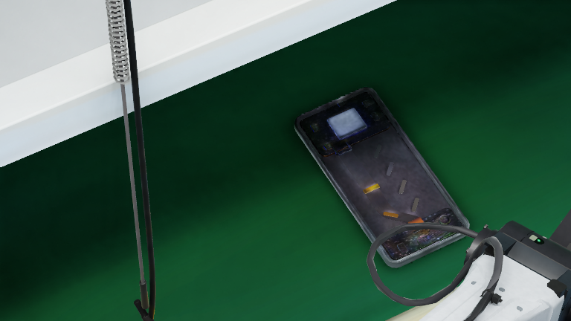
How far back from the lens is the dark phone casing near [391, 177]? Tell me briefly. 194 centimeters, roughly.
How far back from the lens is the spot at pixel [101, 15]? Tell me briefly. 141 centimeters, roughly.
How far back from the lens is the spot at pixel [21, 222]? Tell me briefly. 192 centimeters, roughly.
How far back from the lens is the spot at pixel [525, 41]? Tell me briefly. 203 centimeters, roughly.
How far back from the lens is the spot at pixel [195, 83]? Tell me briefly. 142 centimeters, roughly.
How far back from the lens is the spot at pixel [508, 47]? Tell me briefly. 203 centimeters, roughly.
